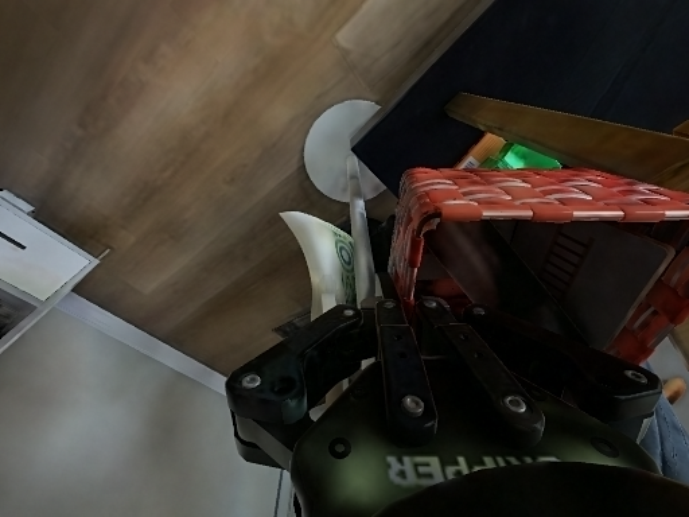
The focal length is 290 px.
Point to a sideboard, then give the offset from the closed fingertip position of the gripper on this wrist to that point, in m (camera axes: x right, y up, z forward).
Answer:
(39, 268), offset (-1.195, -0.021, 0.928)

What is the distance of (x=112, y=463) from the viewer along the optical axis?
1.320m

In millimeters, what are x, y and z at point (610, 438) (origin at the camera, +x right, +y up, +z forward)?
(63, -43, 68)

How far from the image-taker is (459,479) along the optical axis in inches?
1.51

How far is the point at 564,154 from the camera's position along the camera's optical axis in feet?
1.018

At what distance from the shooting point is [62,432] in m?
1.241

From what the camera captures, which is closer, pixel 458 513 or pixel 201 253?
pixel 458 513

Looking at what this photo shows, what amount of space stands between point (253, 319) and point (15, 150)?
1.189 m

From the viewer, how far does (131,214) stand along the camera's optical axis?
4.086 ft

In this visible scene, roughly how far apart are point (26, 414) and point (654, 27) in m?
2.289

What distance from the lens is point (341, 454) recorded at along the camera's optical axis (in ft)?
0.209

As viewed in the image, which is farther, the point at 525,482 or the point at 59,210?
the point at 59,210

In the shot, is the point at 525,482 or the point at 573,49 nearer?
the point at 525,482

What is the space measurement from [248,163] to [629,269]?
116.3 cm

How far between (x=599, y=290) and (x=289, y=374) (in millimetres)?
171

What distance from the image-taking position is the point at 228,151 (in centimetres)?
108.8

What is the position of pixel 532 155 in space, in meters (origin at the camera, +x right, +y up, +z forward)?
(0.438, 0.240, 0.669)

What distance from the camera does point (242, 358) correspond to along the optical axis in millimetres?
1866
